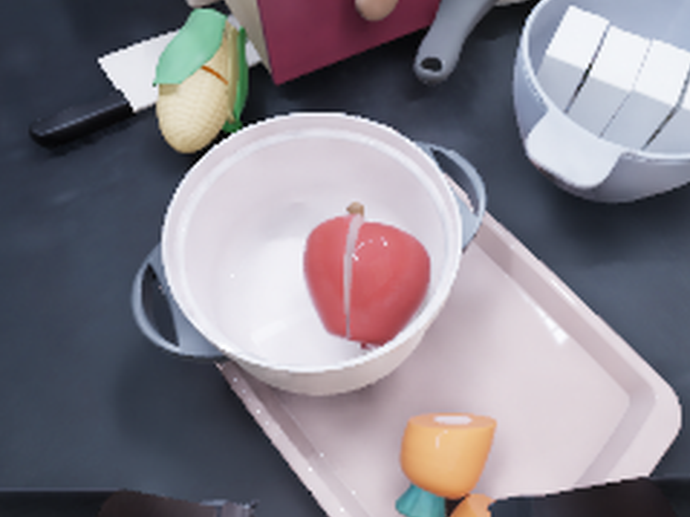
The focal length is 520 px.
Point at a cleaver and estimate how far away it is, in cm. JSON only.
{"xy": [137, 59], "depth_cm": 31.2}
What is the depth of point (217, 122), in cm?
28.0
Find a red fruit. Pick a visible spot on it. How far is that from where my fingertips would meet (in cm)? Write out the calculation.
Where the fingertips would meet: pixel (373, 514), depth: about 13.9 cm
Red fruit: pixel (353, 255), depth: about 20.3 cm
Ahead = object depth - fingertip depth = 20.3 - 13.9 = 6.4 cm
Right of the fingertips: about -0.7 cm
Down from the fingertips: about -7.5 cm
Total distance = sqrt(ahead^2 + right^2 + down^2) = sqrt(6.4^2 + (-0.7)^2 + (-7.5)^2) = 9.9 cm
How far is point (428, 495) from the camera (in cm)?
20.1
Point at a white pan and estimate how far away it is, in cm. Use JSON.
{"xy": [469, 7], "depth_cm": 29.7}
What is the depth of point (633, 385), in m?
0.236
